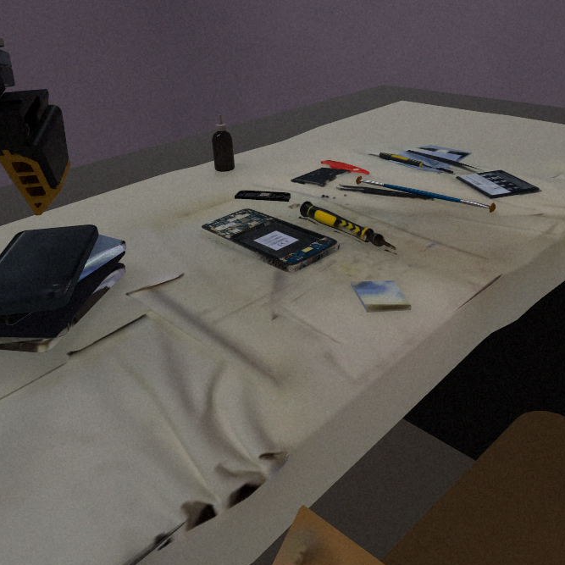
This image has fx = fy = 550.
Find the distance between the black tweezers @ (x=363, y=191) and the camera. (Unit: millimeters) Write numbers in words. Six hundred sixty-two millimetres
i need the depth for the disassembled phone @ (x=255, y=234)
(Unit: millimeters) Write numbers in words. Five hundred sixty-five millimetres
Give the depth of pixel (x=53, y=144) relative to the camera. (Unit: millimeters) Write numbers in words. Three hundred forty-three millimetres
Which of these two is further from the camera: the black rounded rectangular slab @ (x=43, y=274), pixel (x=257, y=191)? Pixel (x=257, y=191)
How distant is the blue double ended brush @ (x=401, y=188) from the disassembled phone @ (x=255, y=234)? (Unit: millimeters) Write numbers in words. Two hundred one millimetres
The blue double ended brush @ (x=401, y=188) — depth? (Unit: millimeters) Write numbers in words. Six hundred fifty-four millimetres
What's the distance from my viewpoint to pixel (x=46, y=309)? (Unit: millimeters) Write numbers in words. Three hundred ninety-three millimetres
